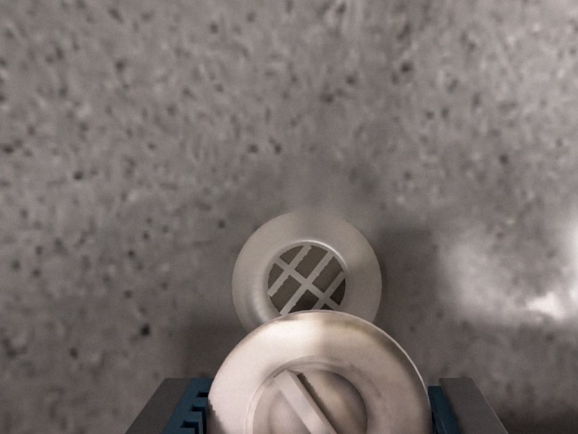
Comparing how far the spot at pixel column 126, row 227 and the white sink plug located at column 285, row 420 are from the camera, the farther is the spot at pixel column 126, row 227.
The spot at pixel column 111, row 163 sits 18.7 cm from the camera.
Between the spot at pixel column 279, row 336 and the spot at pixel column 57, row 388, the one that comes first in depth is the spot at pixel column 279, row 336.
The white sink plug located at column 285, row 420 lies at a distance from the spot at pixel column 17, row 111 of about 14.8 cm.
